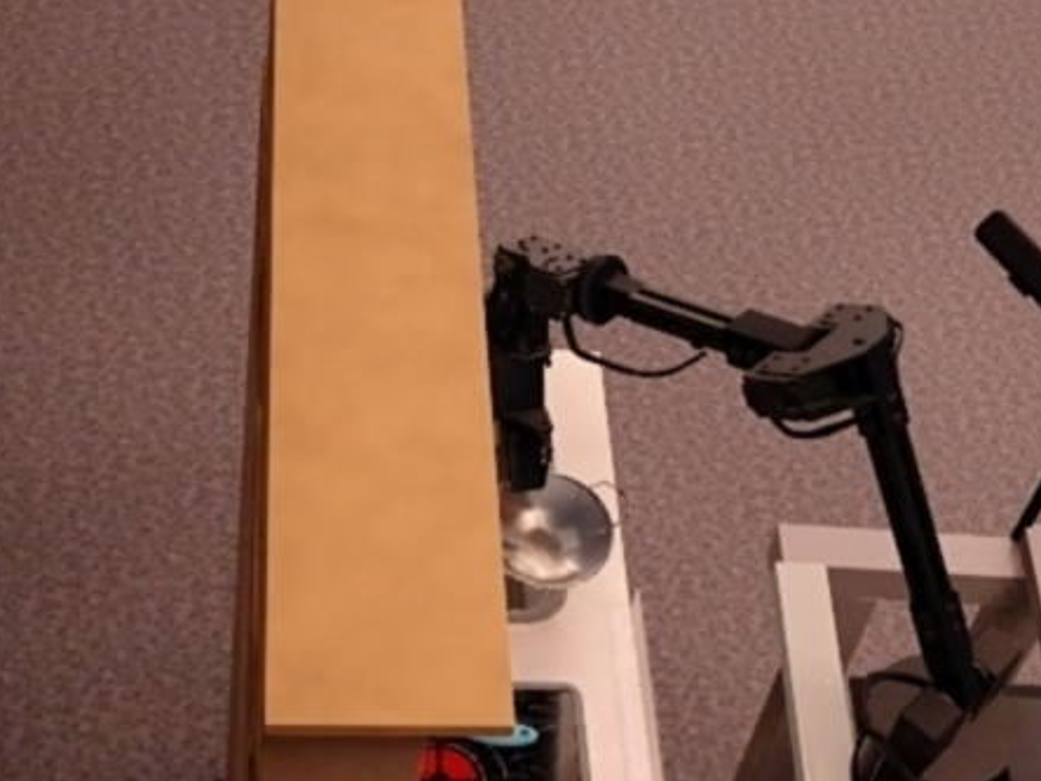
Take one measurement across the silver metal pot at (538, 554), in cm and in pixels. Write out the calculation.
Actual size ~ 8.8 cm
Edge pixels: (563, 474), (563, 588)
Size in pixels = 588 - 474 = 114 px
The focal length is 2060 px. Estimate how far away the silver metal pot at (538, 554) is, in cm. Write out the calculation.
Depth = focal length * actual size / size in pixels = 2060 * 8.8 / 114 = 159.0 cm
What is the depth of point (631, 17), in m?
3.05
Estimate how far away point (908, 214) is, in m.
2.89
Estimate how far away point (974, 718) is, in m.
1.42
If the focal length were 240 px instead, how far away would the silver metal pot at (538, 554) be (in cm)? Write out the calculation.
Depth = focal length * actual size / size in pixels = 240 * 8.8 / 114 = 18.5 cm
